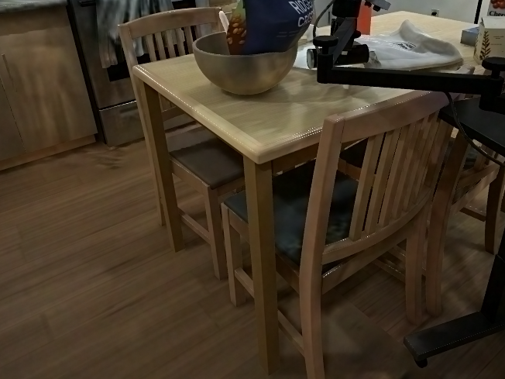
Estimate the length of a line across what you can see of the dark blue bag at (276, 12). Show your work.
Actual span ~ 16.4 cm
Opposite edges: (245, 11), (313, 15)
Span in pixels = sqrt((313 - 245)**2 + (15 - 11)**2) = 68 px
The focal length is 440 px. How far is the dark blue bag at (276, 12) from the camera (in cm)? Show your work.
Depth = focal length * actual span / span in pixels = 440 * 16.4 / 68 = 106.1 cm
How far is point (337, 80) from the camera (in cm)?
71.2
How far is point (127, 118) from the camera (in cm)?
252.1
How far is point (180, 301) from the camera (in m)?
1.523
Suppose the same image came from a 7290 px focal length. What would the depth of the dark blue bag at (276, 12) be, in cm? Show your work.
Depth = focal length * actual span / span in pixels = 7290 * 16.4 / 68 = 1758.2 cm
